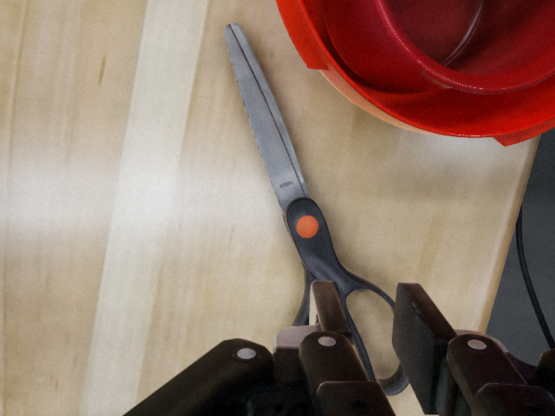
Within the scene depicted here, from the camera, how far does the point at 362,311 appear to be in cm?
27.9

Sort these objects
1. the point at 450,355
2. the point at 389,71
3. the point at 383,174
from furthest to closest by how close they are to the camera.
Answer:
the point at 383,174 > the point at 389,71 > the point at 450,355

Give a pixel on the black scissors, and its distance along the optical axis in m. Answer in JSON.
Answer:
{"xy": [278, 167], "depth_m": 0.251}

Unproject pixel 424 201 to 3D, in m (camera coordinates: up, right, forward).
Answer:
(0.003, 0.076, 0.274)

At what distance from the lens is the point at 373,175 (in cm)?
26.8

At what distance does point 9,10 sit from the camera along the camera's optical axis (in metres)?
0.232

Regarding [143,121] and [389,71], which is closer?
[389,71]

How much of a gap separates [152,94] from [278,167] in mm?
68

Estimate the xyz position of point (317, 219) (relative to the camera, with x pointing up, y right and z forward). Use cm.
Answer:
(-0.6, 1.9, 25.2)

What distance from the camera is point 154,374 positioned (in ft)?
0.884

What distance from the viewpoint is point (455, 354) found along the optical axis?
118 millimetres

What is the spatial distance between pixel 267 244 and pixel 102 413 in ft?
0.396

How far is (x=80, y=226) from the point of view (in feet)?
0.827

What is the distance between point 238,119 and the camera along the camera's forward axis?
254mm

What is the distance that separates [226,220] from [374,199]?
0.076 m

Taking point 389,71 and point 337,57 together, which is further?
point 337,57

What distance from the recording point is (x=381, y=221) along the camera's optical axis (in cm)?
27.2

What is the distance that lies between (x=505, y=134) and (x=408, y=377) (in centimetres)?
9.3
